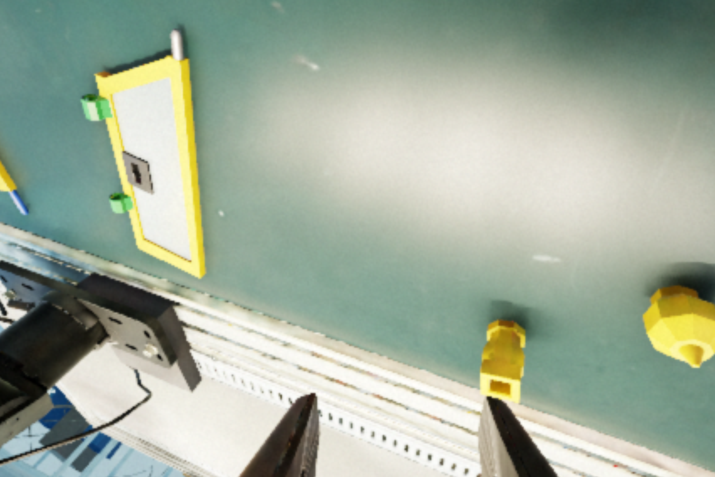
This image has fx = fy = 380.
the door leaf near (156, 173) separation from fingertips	8.6 inches
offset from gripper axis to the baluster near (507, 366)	2.2 inches to the right; 2.6 inches down
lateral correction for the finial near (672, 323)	right
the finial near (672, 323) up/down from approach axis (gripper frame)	0.7 inches down
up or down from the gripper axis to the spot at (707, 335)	down
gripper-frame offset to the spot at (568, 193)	2.8 inches to the right; 0.9 inches up; 3.5 inches forward
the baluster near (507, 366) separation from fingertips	4.6 inches
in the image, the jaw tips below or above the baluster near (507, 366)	below
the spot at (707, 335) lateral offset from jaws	4.6 inches to the right
